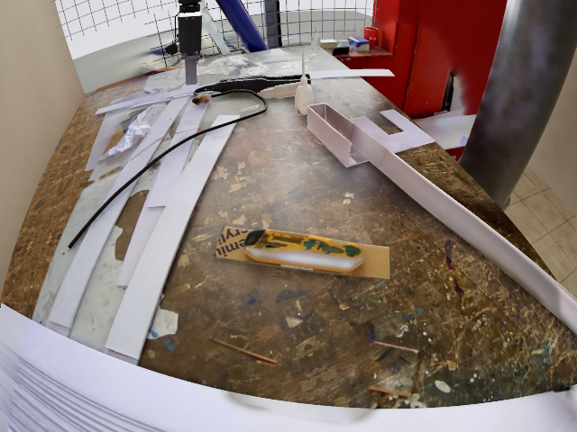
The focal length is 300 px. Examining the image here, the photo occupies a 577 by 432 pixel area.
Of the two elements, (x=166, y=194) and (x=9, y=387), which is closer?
(x=9, y=387)

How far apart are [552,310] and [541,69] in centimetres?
40.2

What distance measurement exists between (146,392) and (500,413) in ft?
1.199

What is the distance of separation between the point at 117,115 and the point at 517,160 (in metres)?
0.928

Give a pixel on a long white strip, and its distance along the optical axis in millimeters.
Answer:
[179,212], 409 millimeters

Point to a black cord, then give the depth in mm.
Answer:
(180, 143), 508 mm

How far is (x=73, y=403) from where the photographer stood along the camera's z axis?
219mm

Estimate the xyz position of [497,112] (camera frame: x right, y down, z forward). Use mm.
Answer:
(412, -204, 469)

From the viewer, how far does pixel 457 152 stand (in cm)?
118.1

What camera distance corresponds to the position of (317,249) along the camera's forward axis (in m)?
0.341

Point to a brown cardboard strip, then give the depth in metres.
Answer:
(373,263), 0.347 metres

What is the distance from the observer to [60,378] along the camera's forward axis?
0.241 m

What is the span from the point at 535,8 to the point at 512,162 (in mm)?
319

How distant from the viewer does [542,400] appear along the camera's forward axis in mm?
202

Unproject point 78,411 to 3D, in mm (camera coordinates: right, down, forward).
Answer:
(-221, 207, 214)

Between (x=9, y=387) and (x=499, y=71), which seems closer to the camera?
(x=9, y=387)

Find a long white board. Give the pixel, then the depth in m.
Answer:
(188, 89), 0.699 m

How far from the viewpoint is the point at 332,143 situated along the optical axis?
486 millimetres

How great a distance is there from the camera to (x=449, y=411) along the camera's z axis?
22.0 cm

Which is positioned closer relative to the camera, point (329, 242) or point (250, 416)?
point (250, 416)

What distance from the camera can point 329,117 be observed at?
0.536 metres
